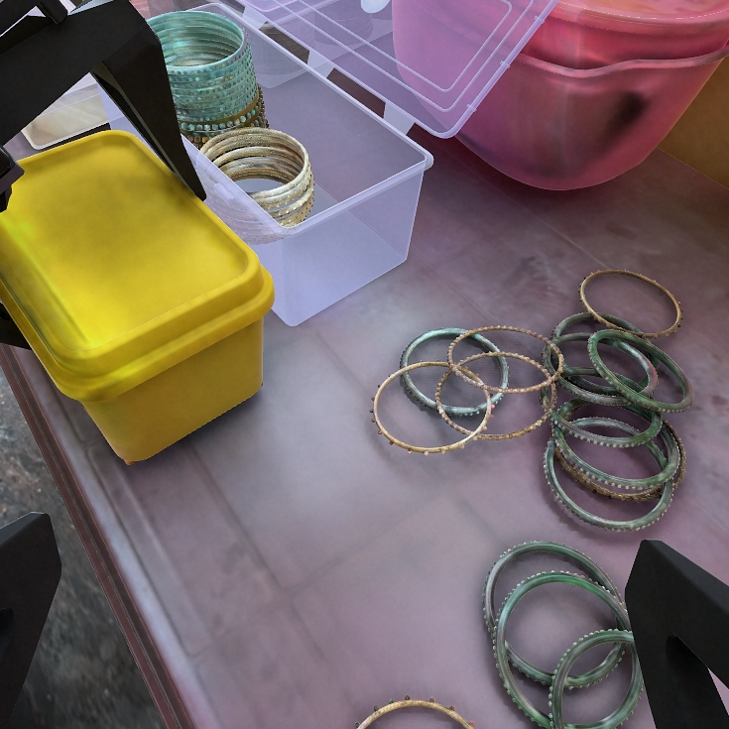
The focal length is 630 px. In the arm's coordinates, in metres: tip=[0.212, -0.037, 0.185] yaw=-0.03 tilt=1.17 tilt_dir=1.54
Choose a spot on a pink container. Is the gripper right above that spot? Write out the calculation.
Pink container: at (584, 132)
Where the gripper would land: (337, 712)
Error right in the image ≈ 0.122 m
Error up in the image ≈ 0.279 m
Image right, in the arm's axes = (cos(yaw), sin(yaw)) = (cos(-0.03), sin(-0.03)) = (1.000, -0.030)
Image up, in the arm's axes = (-sin(yaw), cos(yaw)) = (0.030, 1.000)
Move = error right × image right + error up × image up = 0.122 × (1.000, -0.030) + 0.279 × (0.030, 1.000) = (0.130, 0.275) m
New position = tip + move = (0.212, -0.037) + (0.130, 0.275) = (0.342, 0.238) m
Length of the move = √(0.130² + 0.275²) = 0.304 m
Lined up (within 0.02 m)? 0.304 ≥ 0.02, so no
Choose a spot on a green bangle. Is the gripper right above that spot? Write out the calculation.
Green bangle: at (623, 347)
Where the gripper would land: (337, 712)
Error right in the image ≈ 0.137 m
Error up in the image ≈ 0.167 m
Image right, in the arm's axes = (cos(yaw), sin(yaw)) = (cos(-0.03), sin(-0.03)) = (1.000, -0.030)
Image up, in the arm's axes = (-sin(yaw), cos(yaw)) = (0.030, 1.000)
Move = error right × image right + error up × image up = 0.137 × (1.000, -0.030) + 0.167 × (0.030, 1.000) = (0.142, 0.163) m
New position = tip + move = (0.212, -0.037) + (0.142, 0.163) = (0.354, 0.126) m
Length of the move = √(0.142² + 0.163²) = 0.216 m
Lined up (within 0.02 m)? 0.216 ≥ 0.02, so no
